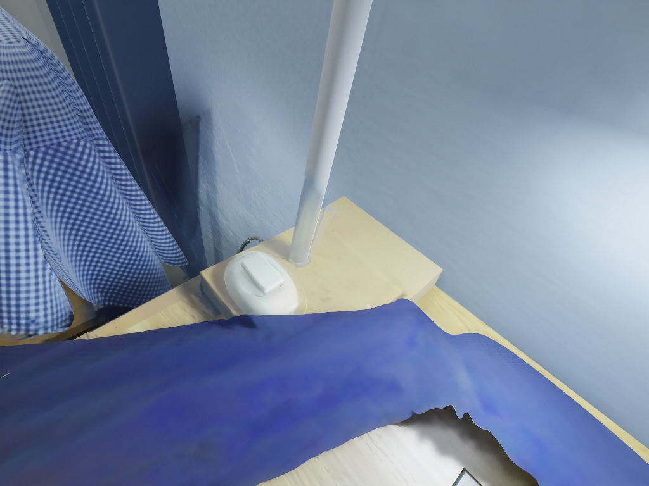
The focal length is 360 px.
Is the light wooden slab at <331, 238> out past 20 cm from the camera? Write 1 for yes and 0 for no. -> 1
distance camera the spot at pixel <596, 484>
Measure in centimetres. Just the number. -> 23.6
The white rocker switch at <262, 269> to the light wooden slab at <331, 238>, how far in centimetres? Just the number. -> 9.4
Based on this photo, what's the distance between the spot at pixel <591, 450> and the spot at pixel <269, 340> in centimetres? Just the number. -> 23.9
Seen from the camera, which is farther off, the spot at pixel <348, 88> or the white rocker switch at <262, 269>? -> white rocker switch at <262, 269>
